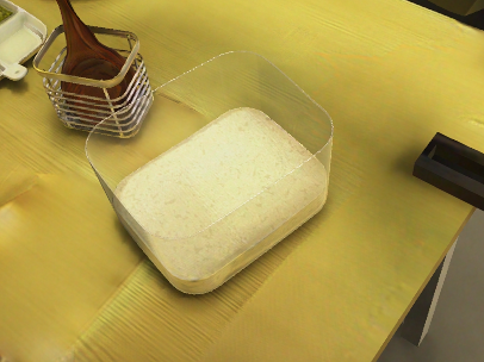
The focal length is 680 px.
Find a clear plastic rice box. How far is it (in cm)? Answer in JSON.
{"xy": [223, 81], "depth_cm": 69.6}
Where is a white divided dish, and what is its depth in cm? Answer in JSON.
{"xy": [10, 42], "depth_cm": 86.0}
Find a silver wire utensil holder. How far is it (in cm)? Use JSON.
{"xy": [70, 120], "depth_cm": 76.6}
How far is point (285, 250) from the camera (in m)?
0.660
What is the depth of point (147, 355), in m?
0.606
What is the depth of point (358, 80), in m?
0.789
